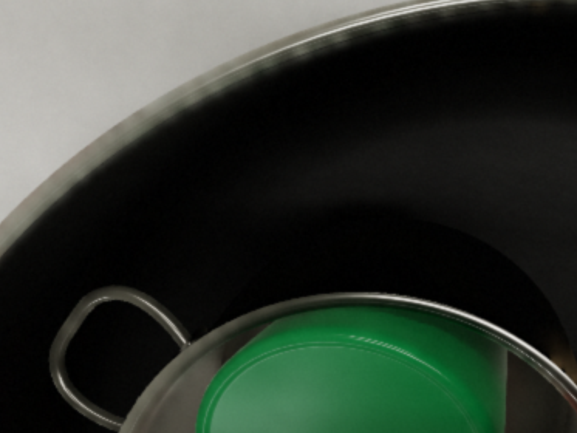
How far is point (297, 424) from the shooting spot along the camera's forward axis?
5.53 inches

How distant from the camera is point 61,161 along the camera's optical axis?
24.8 cm

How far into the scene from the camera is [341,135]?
0.223 m

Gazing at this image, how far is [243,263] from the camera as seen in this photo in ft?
0.768

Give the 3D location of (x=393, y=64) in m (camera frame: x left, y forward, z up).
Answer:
(-0.025, 0.210, 0.035)

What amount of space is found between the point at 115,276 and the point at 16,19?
0.070 meters

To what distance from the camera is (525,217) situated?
0.222 m

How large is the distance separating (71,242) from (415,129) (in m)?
0.086

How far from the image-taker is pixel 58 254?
18.1cm

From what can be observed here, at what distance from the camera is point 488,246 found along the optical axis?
19.2 cm

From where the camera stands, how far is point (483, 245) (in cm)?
19.1

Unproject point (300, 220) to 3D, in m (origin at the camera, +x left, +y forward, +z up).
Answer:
(-0.003, 0.230, -0.001)

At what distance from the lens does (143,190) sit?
207 mm

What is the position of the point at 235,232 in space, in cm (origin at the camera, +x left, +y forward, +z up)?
(1.3, 23.2, -0.4)

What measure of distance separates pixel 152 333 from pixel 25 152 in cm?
5.8

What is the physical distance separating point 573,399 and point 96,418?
7.9cm
